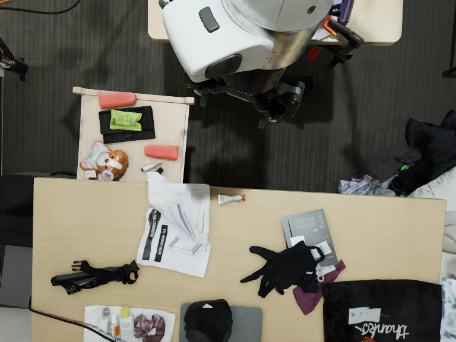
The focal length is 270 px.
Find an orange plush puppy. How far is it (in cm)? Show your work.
Pixel: (119, 162)
Edges: (86, 156), (122, 171)
Span in pixels = sqrt((122 - 86)^2 + (171 - 156)^2) = 39 px
True span: about 11.6 cm
Distance from the camera = focal length * true span / span in pixels = 270 * 11.6 / 39 = 80.3 cm
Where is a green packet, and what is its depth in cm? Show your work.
Pixel: (127, 123)
Edges: (111, 119), (138, 121)
Span in pixels = sqrt((138 - 111)^2 + (121 - 119)^2) = 27 px
True span: about 8.5 cm
Distance from the camera = focal length * true span / span in pixels = 270 * 8.5 / 27 = 85.0 cm
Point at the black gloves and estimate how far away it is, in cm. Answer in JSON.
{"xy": [278, 275], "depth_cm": 76.0}
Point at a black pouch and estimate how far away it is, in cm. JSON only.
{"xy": [147, 130], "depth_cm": 86.8}
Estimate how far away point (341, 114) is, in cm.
154.1
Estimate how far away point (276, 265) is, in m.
0.78
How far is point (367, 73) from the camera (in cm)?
152.8
